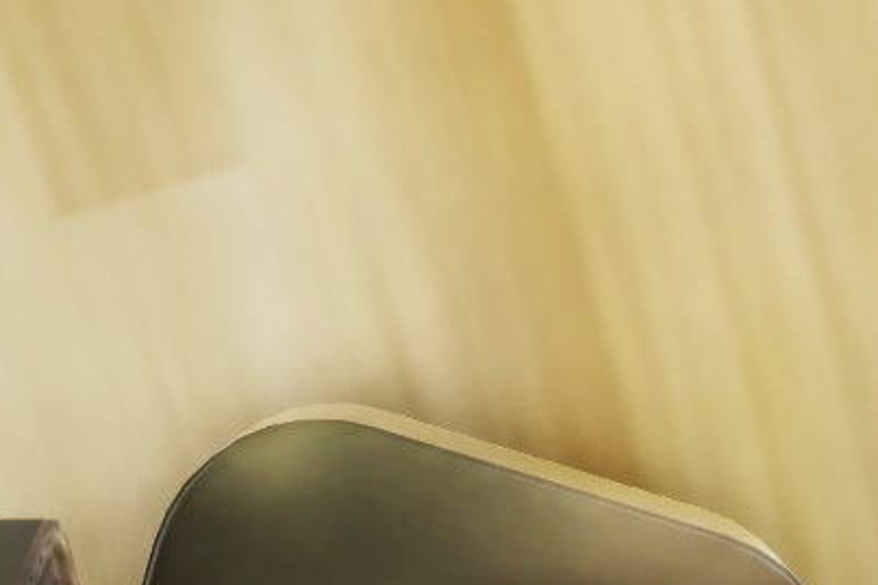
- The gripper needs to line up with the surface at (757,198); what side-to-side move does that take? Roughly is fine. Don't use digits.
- right three centimetres
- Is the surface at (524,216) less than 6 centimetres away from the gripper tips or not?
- yes
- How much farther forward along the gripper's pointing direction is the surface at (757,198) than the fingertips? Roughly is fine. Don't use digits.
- three centimetres
